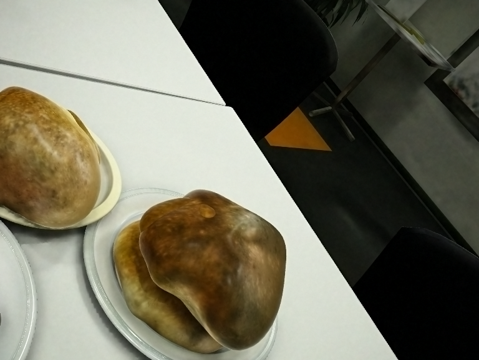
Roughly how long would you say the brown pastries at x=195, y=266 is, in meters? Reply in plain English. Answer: At its longest, the brown pastries at x=195, y=266 measures roughly 0.121 m.
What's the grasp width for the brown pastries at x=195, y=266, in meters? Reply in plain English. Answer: For the brown pastries at x=195, y=266, the width is 0.086 m.
